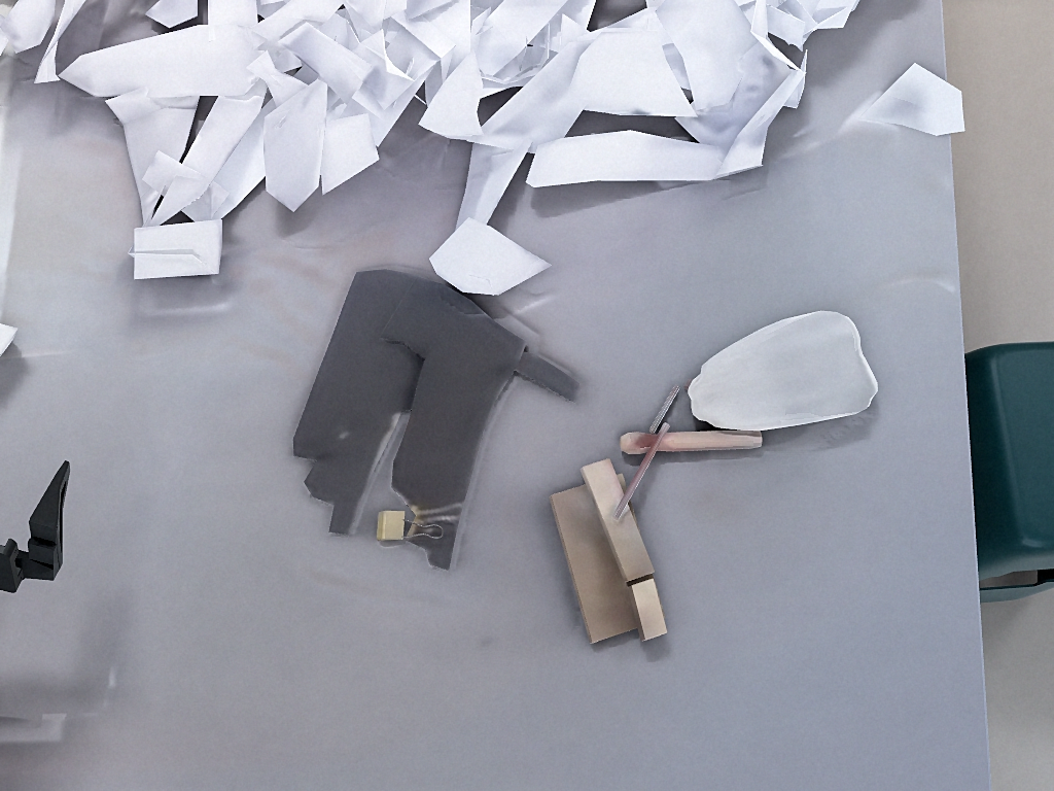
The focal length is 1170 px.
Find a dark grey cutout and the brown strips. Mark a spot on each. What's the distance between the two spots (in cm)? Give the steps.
Dark grey cutout: at (362, 411), depth ~ 112.5 cm
Brown strips: at (598, 617), depth ~ 110.2 cm
Offset across the image ~ 29.6 cm
Depth offset = 112.5 - 110.2 = 2.3 cm
Total distance = sqrt(offset across the image**2 + depth offset**2) = sqrt(29.6**2 + 2.3**2) = 29.7 cm
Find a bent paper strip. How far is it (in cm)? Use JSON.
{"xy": [195, 255], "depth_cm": 108.9}
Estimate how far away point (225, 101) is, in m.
1.14
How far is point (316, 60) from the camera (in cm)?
112.9
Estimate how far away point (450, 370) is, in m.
1.14
